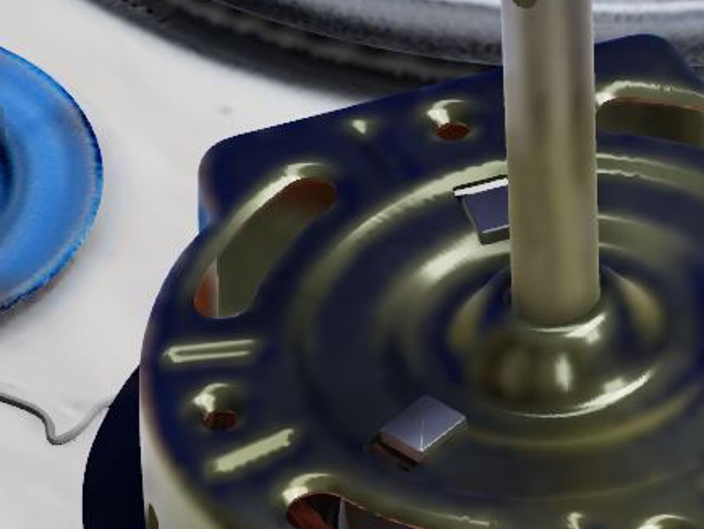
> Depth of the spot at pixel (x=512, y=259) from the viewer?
Around 50.7 cm.
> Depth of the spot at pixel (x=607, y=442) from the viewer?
Around 50.0 cm.
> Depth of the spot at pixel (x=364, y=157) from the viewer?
Around 53.5 cm.
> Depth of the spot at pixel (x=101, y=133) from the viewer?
Around 69.3 cm.
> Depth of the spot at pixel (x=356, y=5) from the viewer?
Around 69.2 cm.
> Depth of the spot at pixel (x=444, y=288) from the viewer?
Around 52.2 cm.
